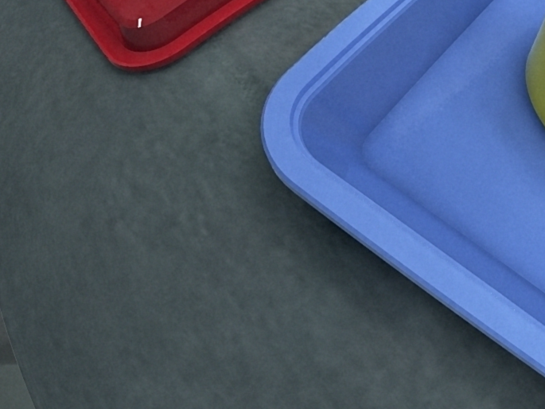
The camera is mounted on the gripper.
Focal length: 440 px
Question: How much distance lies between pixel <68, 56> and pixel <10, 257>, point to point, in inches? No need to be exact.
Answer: I'd say 6 inches.

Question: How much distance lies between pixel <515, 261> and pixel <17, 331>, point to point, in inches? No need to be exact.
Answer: I'd say 10 inches.

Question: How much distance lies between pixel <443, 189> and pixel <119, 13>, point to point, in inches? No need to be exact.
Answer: I'd say 8 inches.

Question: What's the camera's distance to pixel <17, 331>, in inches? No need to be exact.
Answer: It's roughly 8 inches from the lens.

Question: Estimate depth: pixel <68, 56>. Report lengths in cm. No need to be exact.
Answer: The camera is 28 centimetres from pixel <68, 56>.

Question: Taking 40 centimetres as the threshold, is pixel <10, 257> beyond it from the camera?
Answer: no

